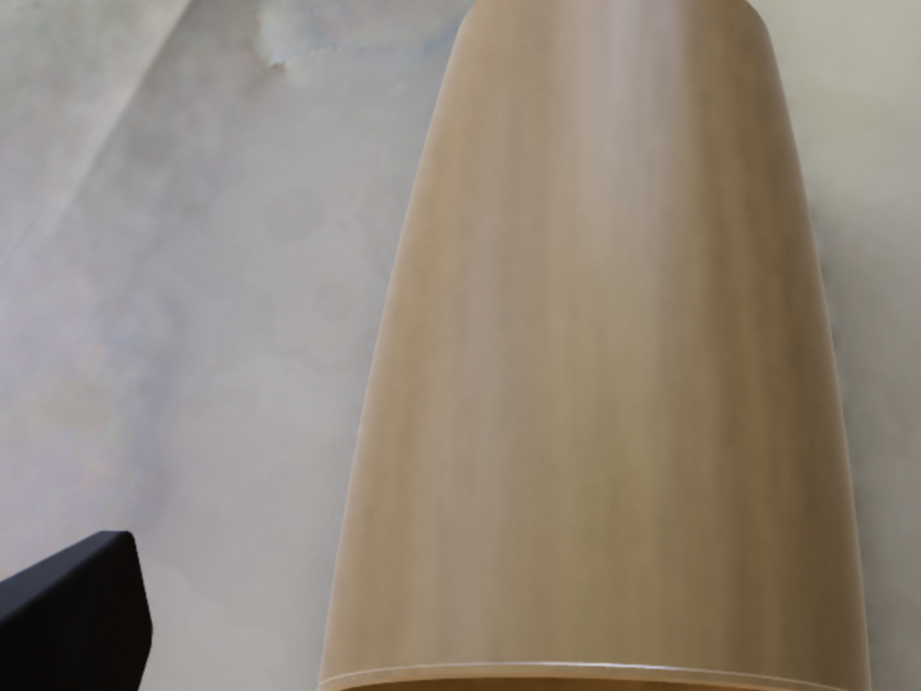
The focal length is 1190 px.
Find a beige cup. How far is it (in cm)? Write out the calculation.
Position in the image: (564, 193)
Opposite edges: (375, 347), (833, 347)
Size in the image = 833 - 375 = 458 px
Real size: about 6.0 cm
Distance = focal length * real size / size in the image = 1190 * 6.0 / 458 = 15.6 cm
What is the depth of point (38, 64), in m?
0.23
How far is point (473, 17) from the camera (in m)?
0.18
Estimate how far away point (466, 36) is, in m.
0.18
